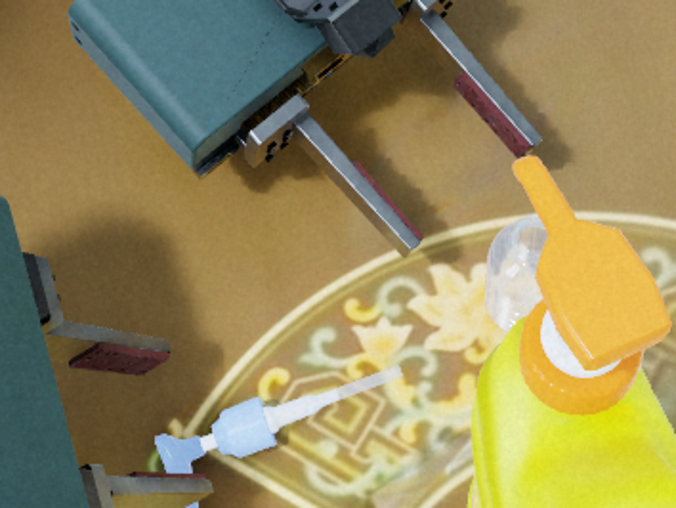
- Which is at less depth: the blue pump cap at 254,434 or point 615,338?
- That would be point 615,338.
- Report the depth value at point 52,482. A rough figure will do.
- The camera is 44 centimetres from point 52,482.
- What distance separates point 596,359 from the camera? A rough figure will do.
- Maybe 33 centimetres.
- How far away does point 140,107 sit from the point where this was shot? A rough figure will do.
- Point 140,107 sits about 57 centimetres away.
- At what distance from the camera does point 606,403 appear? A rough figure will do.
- Somewhere near 37 centimetres.
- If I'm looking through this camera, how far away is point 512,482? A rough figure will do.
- The depth is 39 centimetres.
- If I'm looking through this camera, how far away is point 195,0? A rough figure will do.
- Depth: 55 centimetres.
